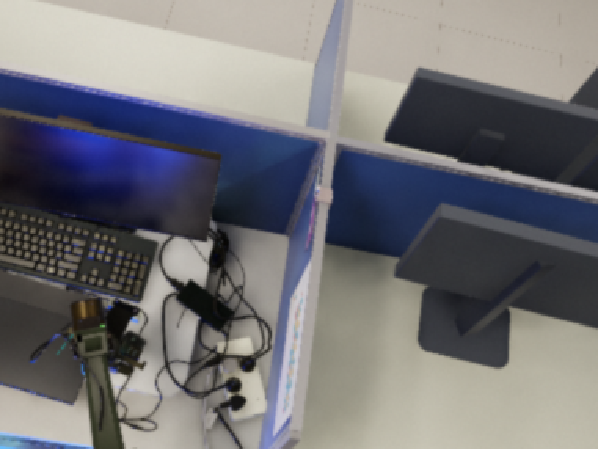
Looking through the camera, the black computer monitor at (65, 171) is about 1.44m away.
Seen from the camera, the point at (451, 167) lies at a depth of 1.54m.
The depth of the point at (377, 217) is 1.76m.
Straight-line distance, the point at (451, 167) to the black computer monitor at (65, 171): 0.79m.
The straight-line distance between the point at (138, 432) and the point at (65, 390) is 0.19m.
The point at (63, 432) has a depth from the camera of 1.58m.
